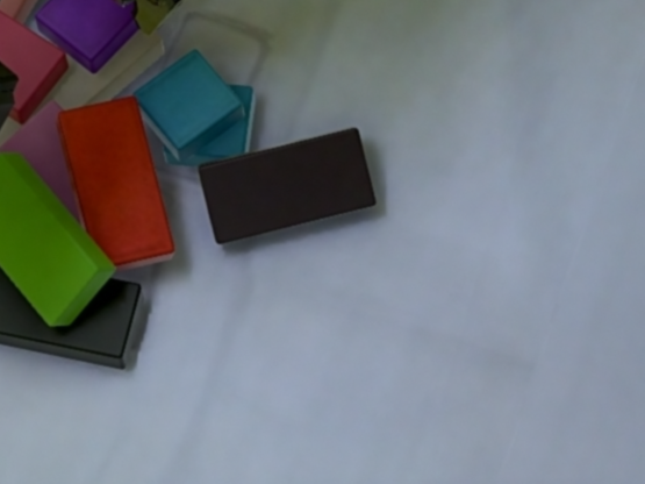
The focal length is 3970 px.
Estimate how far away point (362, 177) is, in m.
1.43
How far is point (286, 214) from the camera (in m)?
1.43
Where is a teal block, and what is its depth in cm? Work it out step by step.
Location: (198, 116)
Edges: (153, 130), (223, 80)
Apparent span = sqrt((223 - 153)^2 + (130 - 80)^2) = 86 px
Real span: about 3.1 cm
Distance = focal length * real span / apparent span = 3970 * 3.1 / 86 = 143.1 cm
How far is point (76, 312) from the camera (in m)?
1.41
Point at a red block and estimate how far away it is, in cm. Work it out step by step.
Location: (135, 241)
Edges: (94, 103), (135, 267)
Apparent span = sqrt((135 - 94)^2 + (267 - 103)^2) = 169 px
Real span: about 6.1 cm
Distance = focal length * real span / apparent span = 3970 * 6.1 / 169 = 143.3 cm
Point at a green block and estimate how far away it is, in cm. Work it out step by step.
Location: (45, 230)
Edges: (1, 266), (68, 210)
Apparent span = sqrt((68 - 1)^2 + (266 - 210)^2) = 87 px
Real span: about 3.1 cm
Distance = focal length * real span / apparent span = 3970 * 3.1 / 87 = 141.5 cm
